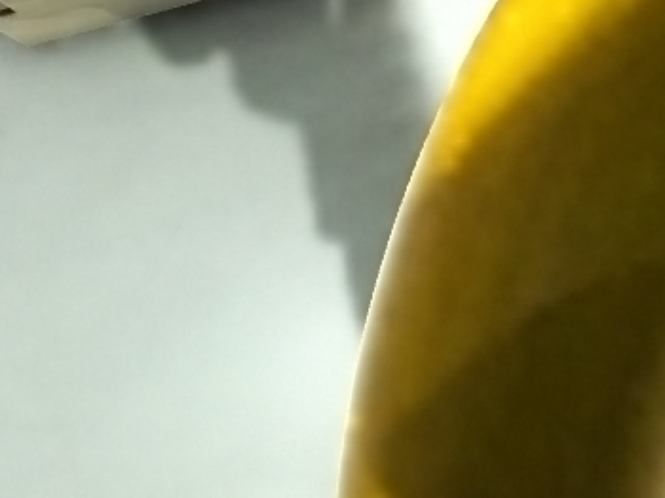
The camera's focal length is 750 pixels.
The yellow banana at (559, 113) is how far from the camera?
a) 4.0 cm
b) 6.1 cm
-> b
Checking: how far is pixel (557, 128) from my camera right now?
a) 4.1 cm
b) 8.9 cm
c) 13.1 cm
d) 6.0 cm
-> d
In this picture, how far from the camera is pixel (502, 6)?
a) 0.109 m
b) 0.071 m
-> b
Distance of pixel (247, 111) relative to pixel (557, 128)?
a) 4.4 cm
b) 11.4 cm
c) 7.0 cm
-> b
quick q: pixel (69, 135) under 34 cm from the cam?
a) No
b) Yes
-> b
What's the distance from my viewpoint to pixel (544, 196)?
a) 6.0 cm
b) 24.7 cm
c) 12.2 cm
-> a
